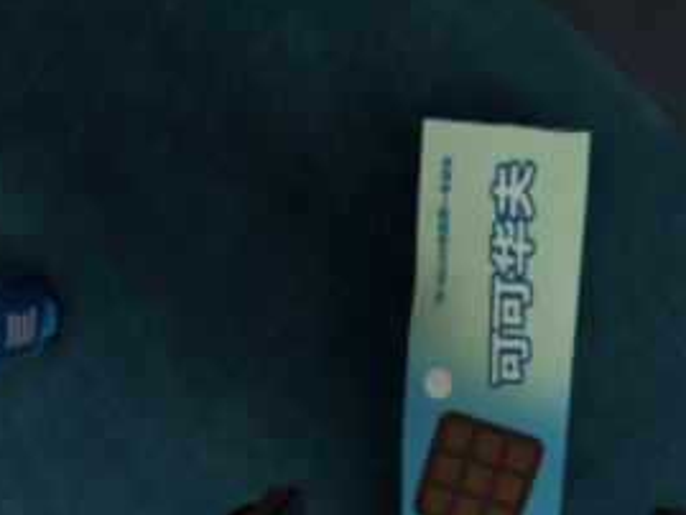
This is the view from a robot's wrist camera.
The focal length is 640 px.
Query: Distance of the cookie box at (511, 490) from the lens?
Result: 198 millimetres
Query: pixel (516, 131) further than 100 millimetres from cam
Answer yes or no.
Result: yes
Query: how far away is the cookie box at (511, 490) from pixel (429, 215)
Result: 95 millimetres
